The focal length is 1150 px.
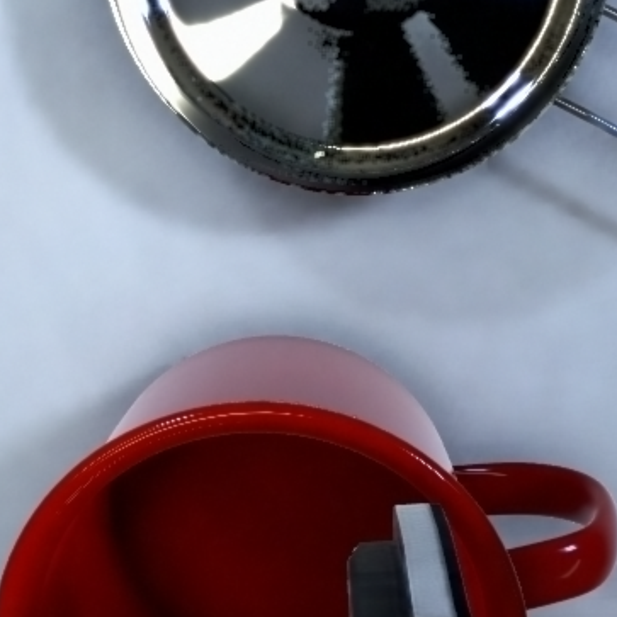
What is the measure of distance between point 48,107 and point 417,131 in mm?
84

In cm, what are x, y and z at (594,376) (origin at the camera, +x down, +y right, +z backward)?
(1.6, 6.6, -26.6)

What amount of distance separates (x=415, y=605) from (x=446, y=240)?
0.143 m

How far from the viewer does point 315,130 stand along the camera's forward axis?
232mm

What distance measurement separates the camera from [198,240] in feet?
0.859

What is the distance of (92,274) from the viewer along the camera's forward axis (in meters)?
0.264

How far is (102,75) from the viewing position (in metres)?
0.255

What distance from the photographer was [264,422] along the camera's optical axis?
0.186m

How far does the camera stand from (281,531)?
0.270 m

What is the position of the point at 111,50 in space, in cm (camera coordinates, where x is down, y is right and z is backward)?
(-5.7, -4.4, -25.4)

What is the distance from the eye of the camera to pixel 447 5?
225 millimetres

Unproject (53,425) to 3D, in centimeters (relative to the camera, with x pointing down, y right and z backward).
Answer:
(2.7, -6.0, -27.1)

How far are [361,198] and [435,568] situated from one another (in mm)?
135

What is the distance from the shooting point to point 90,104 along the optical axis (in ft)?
0.841

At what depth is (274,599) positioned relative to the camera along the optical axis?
27.4cm
